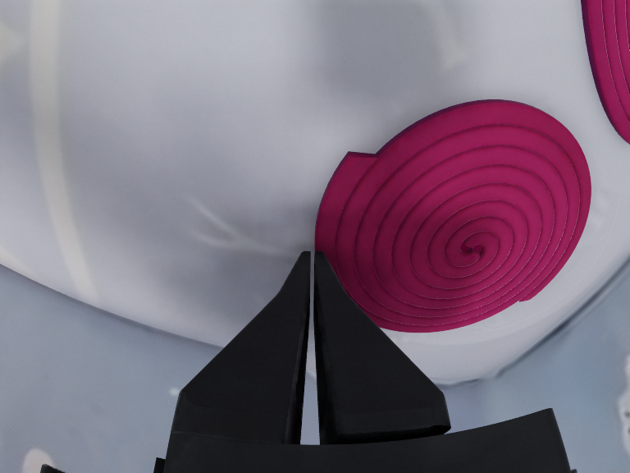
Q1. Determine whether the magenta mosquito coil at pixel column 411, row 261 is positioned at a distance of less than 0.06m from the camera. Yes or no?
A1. no

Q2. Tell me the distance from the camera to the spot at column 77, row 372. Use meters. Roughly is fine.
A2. Looks like 0.13m.

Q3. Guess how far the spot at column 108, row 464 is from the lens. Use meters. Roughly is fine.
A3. Its depth is about 0.10m.

